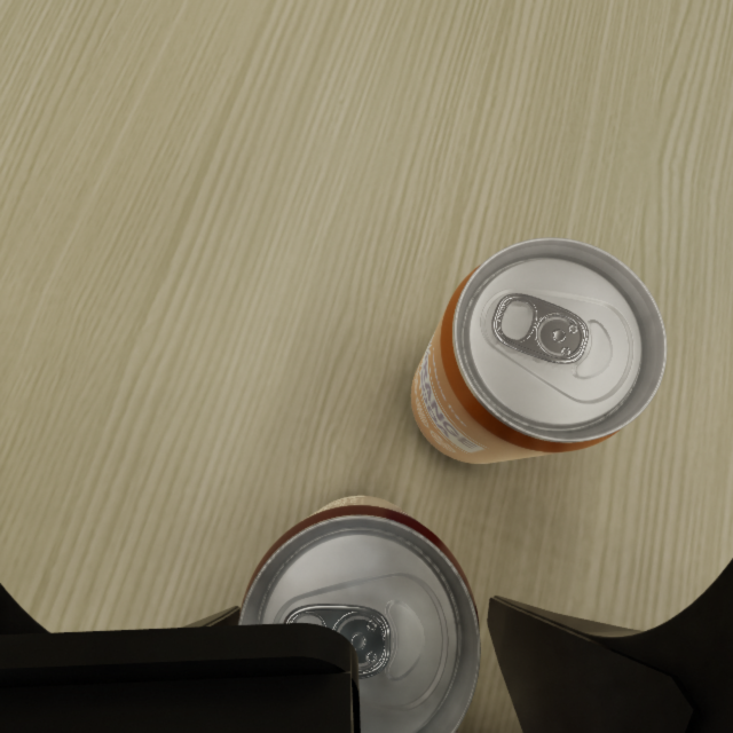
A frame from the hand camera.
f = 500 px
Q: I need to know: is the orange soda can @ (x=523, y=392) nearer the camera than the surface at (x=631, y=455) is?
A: Yes
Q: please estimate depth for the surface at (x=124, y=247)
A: Approximately 243 mm
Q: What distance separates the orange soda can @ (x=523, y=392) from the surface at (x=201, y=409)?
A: Approximately 153 mm
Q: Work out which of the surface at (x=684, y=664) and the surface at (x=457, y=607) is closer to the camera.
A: The surface at (x=684, y=664)
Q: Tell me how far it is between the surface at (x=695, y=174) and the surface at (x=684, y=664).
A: Approximately 265 mm
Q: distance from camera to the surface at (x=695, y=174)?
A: Approximately 254 mm
